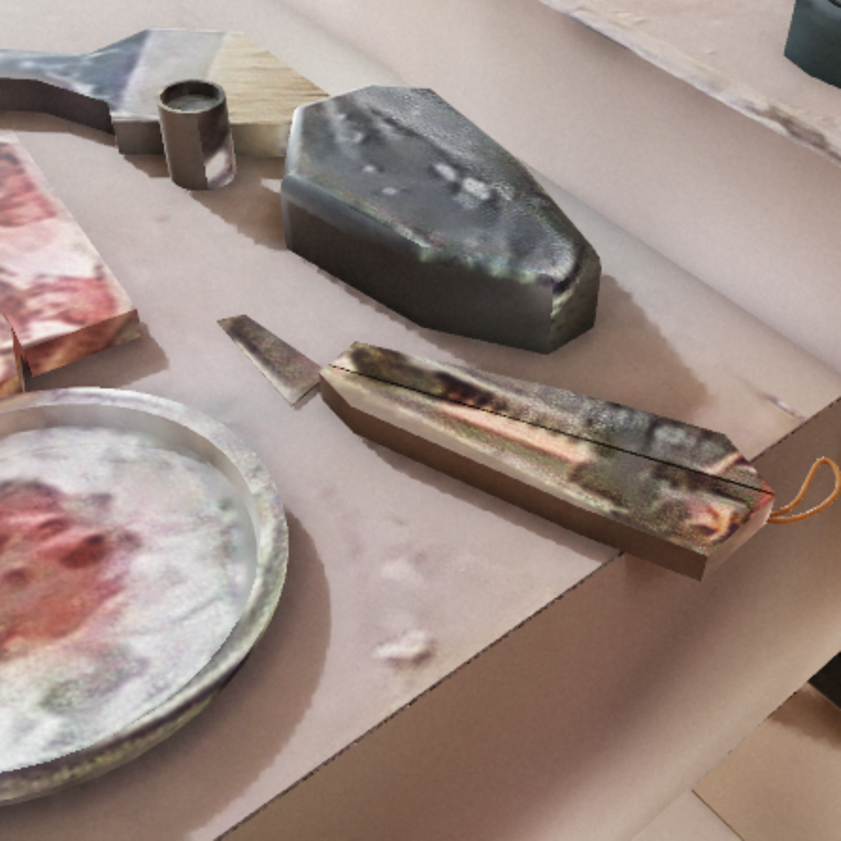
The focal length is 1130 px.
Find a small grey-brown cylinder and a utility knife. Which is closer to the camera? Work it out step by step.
Small grey-brown cylinder: at (200, 163), depth ≈ 50.5 cm
Utility knife: at (655, 432), depth ≈ 40.2 cm
Depths: 40.2 < 50.5
Closer: utility knife
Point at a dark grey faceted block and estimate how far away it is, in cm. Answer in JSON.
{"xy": [434, 259], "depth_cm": 43.3}
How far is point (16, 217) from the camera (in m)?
0.47
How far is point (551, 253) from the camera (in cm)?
43.4
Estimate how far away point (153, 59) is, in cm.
56.3
